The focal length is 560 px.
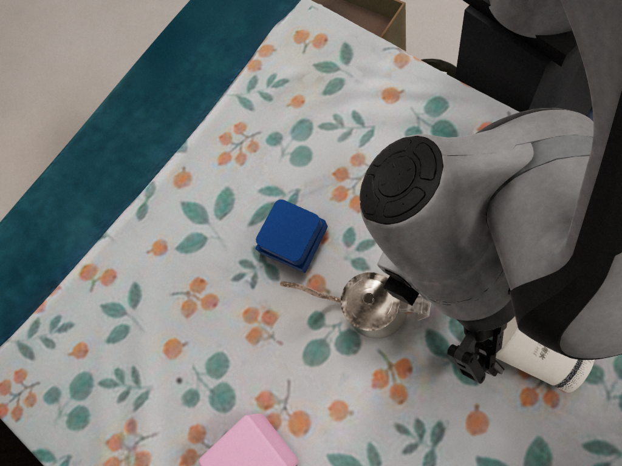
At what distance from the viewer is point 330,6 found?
1.396 metres

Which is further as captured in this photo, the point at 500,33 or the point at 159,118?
the point at 159,118

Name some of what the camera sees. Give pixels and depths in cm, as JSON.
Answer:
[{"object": "pitcher lid", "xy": [377, 312], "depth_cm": 61.2}, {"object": "blue square block", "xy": [293, 237], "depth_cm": 68.6}]

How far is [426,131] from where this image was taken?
744mm

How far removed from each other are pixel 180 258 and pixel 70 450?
0.899ft

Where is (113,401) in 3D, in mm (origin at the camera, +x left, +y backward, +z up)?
(250, -711, -214)

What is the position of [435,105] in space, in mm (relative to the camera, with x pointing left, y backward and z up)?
(-167, -752, 171)

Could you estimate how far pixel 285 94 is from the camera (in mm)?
795

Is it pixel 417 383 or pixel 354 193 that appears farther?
pixel 354 193

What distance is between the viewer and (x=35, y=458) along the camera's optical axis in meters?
1.111

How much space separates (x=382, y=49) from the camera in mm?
787

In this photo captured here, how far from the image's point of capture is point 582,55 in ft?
0.834

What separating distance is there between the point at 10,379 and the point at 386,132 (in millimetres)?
596

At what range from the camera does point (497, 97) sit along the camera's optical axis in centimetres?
90.2

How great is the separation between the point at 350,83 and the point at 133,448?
0.552 m

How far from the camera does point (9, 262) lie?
797mm

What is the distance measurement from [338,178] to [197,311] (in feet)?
0.833

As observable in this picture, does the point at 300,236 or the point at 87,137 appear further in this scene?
the point at 87,137
